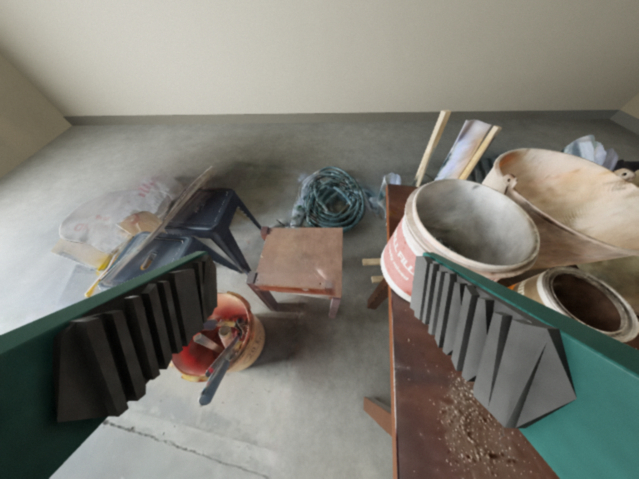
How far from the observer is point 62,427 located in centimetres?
3.4

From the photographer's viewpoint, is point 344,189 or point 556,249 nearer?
point 556,249

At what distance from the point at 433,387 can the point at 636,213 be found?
1.529 ft

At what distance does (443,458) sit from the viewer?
0.278 meters

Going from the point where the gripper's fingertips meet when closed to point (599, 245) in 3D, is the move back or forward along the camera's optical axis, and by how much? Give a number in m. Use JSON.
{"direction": "forward", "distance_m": 0.190}

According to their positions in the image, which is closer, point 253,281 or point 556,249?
point 556,249

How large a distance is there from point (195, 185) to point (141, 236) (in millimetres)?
346

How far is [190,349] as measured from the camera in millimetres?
844

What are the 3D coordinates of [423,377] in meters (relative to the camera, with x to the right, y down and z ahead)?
(0.180, 0.239, 0.331)

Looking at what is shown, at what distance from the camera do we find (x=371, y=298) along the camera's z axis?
1.048 metres

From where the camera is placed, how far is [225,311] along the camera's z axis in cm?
101.2

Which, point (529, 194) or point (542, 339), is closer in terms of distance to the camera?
point (542, 339)

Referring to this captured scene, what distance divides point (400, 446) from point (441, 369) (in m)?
0.133

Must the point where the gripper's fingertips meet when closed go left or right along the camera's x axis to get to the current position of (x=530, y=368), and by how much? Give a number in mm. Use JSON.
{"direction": "right", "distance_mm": 40}

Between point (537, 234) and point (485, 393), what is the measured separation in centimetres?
35.6

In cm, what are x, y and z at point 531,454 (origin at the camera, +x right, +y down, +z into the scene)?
(31.1, 31.6, 28.0)

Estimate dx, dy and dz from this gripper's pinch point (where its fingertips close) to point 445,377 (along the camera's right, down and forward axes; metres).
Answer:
(0.221, 0.222, 0.253)

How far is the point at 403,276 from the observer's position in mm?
360

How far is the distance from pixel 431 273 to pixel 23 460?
0.304ft

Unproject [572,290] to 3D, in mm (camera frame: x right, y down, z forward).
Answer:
(440, 89, 333)

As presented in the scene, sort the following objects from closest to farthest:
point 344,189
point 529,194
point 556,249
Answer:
point 556,249, point 529,194, point 344,189

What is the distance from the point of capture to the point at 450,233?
16.80 inches

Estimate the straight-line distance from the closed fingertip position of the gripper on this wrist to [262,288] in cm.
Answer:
81.5

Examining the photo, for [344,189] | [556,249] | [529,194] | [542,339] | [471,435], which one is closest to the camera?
[542,339]

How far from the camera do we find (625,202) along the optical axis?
0.347 m

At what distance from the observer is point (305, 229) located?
3.128ft

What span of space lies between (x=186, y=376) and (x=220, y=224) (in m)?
0.630
